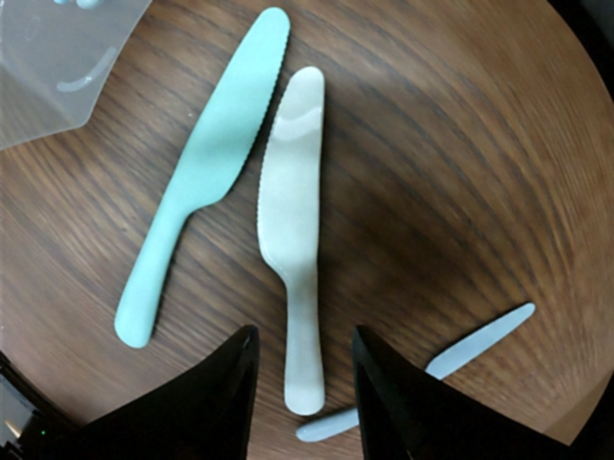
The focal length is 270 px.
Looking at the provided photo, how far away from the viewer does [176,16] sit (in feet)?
0.24

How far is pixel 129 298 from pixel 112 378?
10.7cm

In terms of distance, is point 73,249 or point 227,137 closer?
point 227,137

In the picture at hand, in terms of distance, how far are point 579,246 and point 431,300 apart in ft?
0.36

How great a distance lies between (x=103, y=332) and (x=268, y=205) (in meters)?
0.14

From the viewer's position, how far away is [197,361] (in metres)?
0.13

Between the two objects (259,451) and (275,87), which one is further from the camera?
(259,451)

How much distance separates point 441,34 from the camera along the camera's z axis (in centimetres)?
7.5

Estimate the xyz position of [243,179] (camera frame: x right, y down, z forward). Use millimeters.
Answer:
(-23, -18, 96)

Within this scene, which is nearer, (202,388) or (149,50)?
(202,388)

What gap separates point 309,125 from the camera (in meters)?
0.09

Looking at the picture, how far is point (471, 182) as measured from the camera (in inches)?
3.76

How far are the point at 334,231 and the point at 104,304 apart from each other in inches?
5.18

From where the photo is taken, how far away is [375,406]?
72 millimetres

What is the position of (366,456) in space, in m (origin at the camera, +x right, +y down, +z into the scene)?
(0.018, 0.071, 0.063)

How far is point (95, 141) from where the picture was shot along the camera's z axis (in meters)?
0.09

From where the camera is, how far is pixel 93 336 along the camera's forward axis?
131mm
